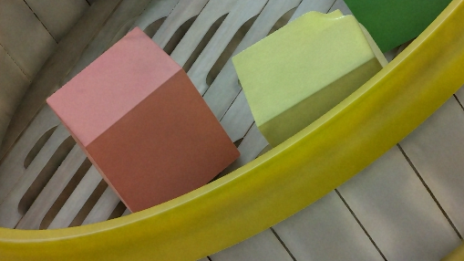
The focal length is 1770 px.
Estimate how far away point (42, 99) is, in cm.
58.0
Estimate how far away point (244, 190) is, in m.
0.420
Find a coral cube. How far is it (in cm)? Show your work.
Pixel: (109, 120)
Edge pixels: (92, 164), (195, 87)
Span in the image = sqrt((195 - 92)**2 + (164 - 87)**2) = 129 px
Physical span ~ 3.5 cm
Distance from the camera = focal length * physical span / span in the image = 1770 * 3.5 / 129 = 48.0 cm
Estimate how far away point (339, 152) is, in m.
0.418
